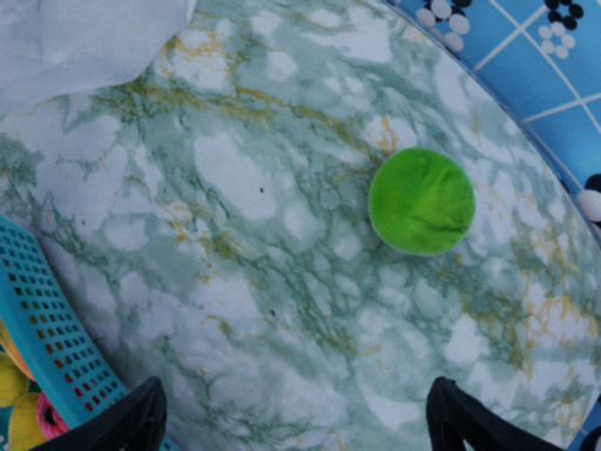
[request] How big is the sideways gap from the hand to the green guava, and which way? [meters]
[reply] right 0.078
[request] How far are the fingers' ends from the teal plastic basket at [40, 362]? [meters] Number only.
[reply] 0.131
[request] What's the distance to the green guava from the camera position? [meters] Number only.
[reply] 0.171
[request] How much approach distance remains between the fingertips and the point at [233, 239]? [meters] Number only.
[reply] 0.145
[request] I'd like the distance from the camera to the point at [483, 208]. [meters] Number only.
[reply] 0.250
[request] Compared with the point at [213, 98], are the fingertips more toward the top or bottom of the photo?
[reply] bottom
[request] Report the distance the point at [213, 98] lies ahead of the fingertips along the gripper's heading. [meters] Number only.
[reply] 0.194
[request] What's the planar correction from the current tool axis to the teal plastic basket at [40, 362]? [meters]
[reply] left 0.129 and down 0.015
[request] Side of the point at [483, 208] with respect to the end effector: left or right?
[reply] right
